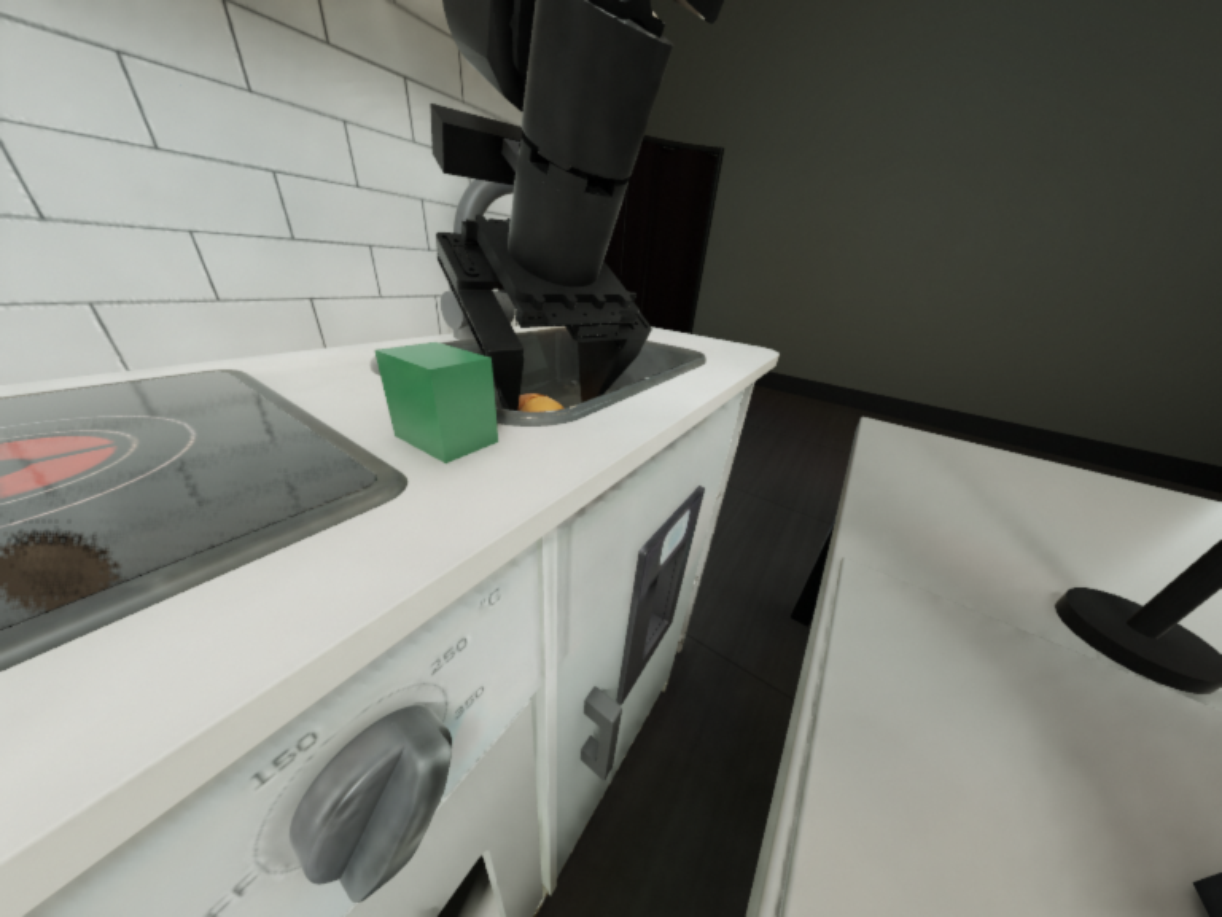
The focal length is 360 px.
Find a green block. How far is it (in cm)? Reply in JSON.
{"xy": [427, 405], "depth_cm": 13.6}
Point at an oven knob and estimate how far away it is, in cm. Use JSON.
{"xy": [363, 782], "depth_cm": 9.4}
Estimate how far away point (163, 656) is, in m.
0.073
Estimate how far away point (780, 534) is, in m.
1.003
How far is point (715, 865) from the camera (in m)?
0.437
